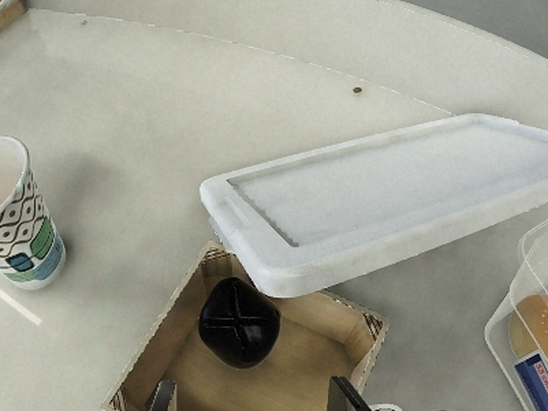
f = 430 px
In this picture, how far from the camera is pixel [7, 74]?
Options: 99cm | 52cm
52cm
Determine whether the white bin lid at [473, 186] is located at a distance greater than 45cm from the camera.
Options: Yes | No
No
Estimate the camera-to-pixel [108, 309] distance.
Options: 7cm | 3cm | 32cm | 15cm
32cm
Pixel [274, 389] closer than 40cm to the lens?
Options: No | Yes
Yes
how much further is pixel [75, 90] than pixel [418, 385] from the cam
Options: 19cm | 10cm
19cm
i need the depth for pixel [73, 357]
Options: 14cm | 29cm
29cm
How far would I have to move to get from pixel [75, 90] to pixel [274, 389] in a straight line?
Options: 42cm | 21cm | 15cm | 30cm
42cm
